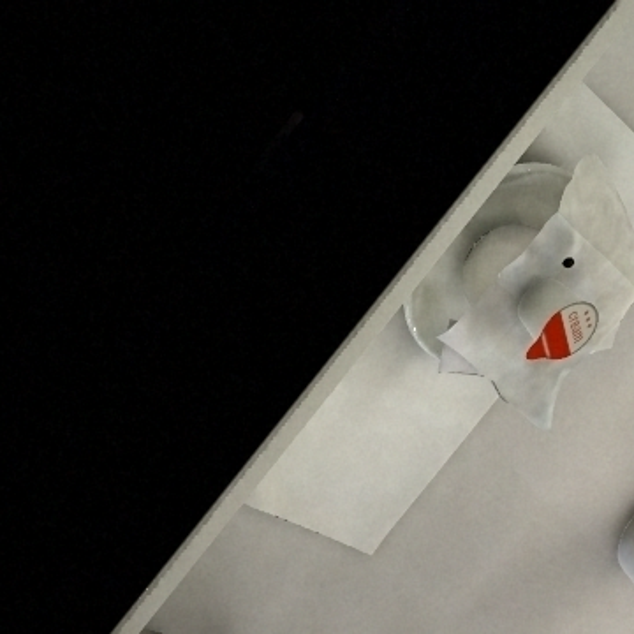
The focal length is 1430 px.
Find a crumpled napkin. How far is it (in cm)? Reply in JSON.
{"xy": [479, 351], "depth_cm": 72.1}
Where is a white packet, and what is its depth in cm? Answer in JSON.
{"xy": [566, 321], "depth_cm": 70.4}
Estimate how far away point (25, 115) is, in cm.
82.2
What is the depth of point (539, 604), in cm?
97.3
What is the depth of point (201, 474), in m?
0.618
